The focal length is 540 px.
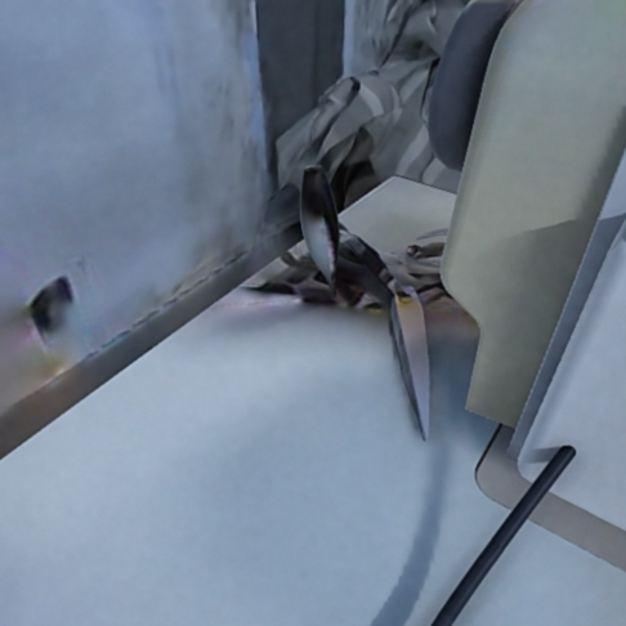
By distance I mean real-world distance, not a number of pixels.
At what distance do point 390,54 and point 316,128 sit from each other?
0.154 m

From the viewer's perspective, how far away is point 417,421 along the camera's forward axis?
295 millimetres

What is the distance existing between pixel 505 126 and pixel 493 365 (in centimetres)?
11.7

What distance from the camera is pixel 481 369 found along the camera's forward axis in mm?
272

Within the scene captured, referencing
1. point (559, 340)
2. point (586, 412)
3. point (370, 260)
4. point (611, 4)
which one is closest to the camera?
point (611, 4)

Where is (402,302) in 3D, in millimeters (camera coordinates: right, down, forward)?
(63, -7, 371)

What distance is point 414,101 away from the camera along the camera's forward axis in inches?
25.91

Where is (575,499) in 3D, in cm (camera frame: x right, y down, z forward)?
(11.7, 8.3, 23.1)

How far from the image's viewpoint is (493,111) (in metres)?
0.200

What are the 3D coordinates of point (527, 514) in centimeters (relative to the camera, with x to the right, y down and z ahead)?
(8.9, 8.3, 21.5)

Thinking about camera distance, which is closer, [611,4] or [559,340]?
[611,4]

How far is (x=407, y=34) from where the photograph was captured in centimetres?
63.3

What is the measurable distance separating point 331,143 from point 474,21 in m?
0.363

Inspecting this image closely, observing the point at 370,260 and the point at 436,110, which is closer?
the point at 436,110

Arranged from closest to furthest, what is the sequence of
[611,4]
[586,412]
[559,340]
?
1. [611,4]
2. [586,412]
3. [559,340]

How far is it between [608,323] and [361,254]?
23.0 centimetres

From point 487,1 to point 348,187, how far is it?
41.2 centimetres

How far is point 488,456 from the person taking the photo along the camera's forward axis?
0.281 m

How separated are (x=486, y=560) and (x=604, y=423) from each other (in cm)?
7.2

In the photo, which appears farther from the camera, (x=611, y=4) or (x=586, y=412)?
(x=586, y=412)

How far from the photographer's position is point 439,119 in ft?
0.763

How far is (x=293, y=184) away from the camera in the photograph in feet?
1.835

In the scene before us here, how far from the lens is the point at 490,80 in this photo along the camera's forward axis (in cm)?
19.8
